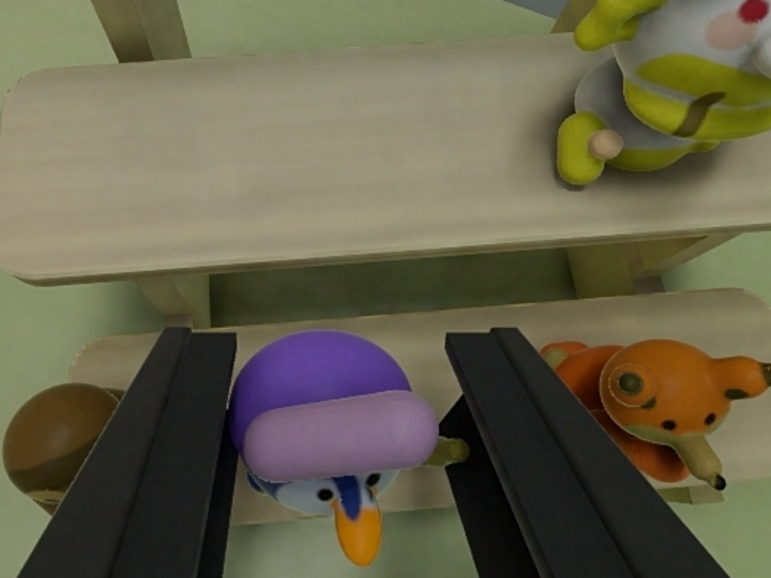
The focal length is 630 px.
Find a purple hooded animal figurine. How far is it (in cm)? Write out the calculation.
Location: (321, 392)
Endpoints: (251, 358), (390, 484)
Size in the image = √((390 - 251)² + (484 - 358)²) = 188 px
Real size ≈ 3.0 cm
Depth = focal length × real size / size in the image = 630 × 3.0 / 188 = 10.1 cm
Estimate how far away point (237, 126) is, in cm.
14.2
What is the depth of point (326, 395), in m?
0.096
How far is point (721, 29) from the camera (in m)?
0.096
